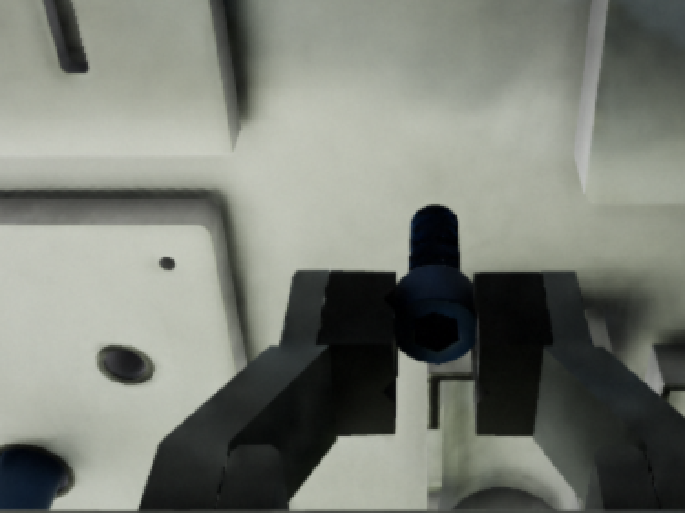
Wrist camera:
Estimate depth: the point at 565,132. I need it in inches.
6.6 in.
does the small blue fastener at 426,294 sit further than 3.5 in away from the lens
Yep.
Work out which of the point at 525,466 and the point at 185,79 is closer to the camera.
The point at 185,79.
9 in — is the point at 592,367 closer than that to the camera?
Yep.
